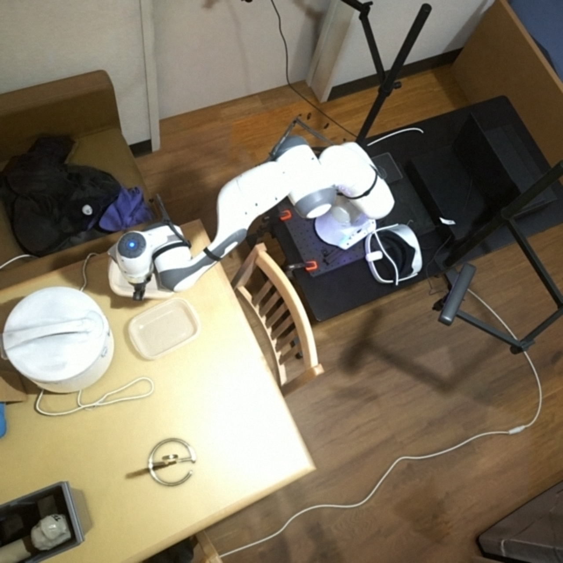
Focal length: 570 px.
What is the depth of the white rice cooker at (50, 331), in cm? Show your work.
True span: about 30.9 cm
Edges: (14, 307), (106, 369)
Span in pixels = sqrt((106 - 14)^2 + (369 - 307)^2) = 111 px
Distance from the camera = focal length * true span / span in pixels = 570 * 30.9 / 111 = 158.7 cm
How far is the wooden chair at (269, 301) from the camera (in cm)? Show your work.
True span: about 46.5 cm
Edges: (248, 256), (307, 382)
Span in pixels = sqrt((307 - 248)^2 + (382 - 256)^2) = 139 px
Distance from the camera = focal length * true span / span in pixels = 570 * 46.5 / 139 = 190.7 cm
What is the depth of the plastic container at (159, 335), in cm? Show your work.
True span: about 21.3 cm
Edges: (132, 343), (196, 312)
Span in pixels = sqrt((196 - 132)^2 + (343 - 312)^2) = 71 px
Distance from the camera = focal length * true span / span in pixels = 570 * 21.3 / 71 = 171.0 cm
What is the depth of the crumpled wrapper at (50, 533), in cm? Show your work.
True span: about 6.8 cm
Edges: (43, 518), (57, 545)
Span in pixels = sqrt((57 - 43)^2 + (545 - 518)^2) = 30 px
Distance from the camera = focal length * true span / span in pixels = 570 * 6.8 / 30 = 129.2 cm
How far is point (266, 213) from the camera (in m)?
2.053
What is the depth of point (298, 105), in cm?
312.0
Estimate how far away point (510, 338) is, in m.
1.524
